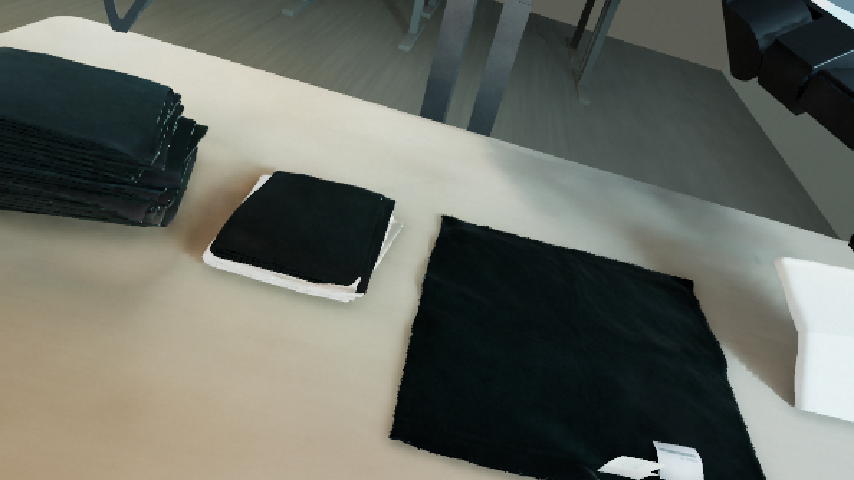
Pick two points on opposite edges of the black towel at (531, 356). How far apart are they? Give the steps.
Real size ≈ 31.2 cm
Edge pixels: (411, 327), (738, 406)
Size in pixels = √((738 - 411)² + (406 - 327)²) = 336 px
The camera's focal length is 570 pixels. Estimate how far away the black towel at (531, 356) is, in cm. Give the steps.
Depth = focal length × real size / size in pixels = 570 × 31.2 / 336 = 52.9 cm
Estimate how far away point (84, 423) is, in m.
0.36
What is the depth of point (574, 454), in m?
0.44
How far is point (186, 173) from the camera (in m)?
0.59
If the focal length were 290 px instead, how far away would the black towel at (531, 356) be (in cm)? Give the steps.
Depth = focal length × real size / size in pixels = 290 × 31.2 / 336 = 26.9 cm
